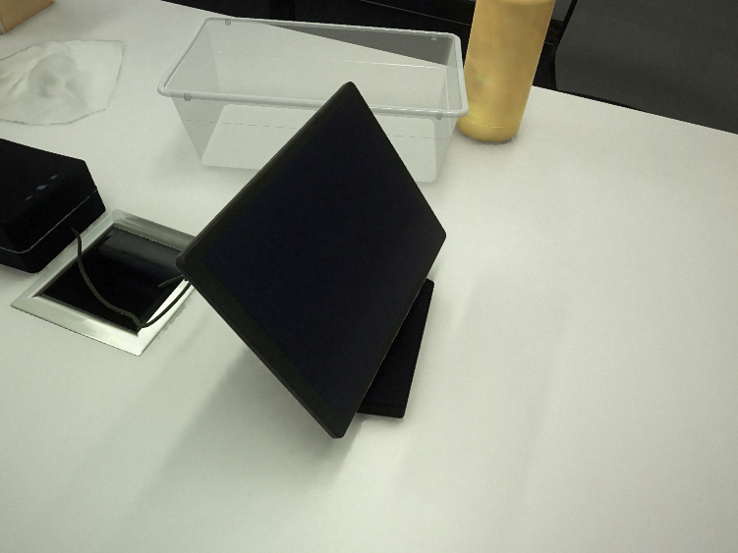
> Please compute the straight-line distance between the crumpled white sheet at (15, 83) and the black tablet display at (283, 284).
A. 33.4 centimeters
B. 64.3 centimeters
B
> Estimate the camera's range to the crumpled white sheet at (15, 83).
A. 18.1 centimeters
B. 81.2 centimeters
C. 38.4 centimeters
B
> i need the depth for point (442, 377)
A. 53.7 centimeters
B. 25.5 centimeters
A
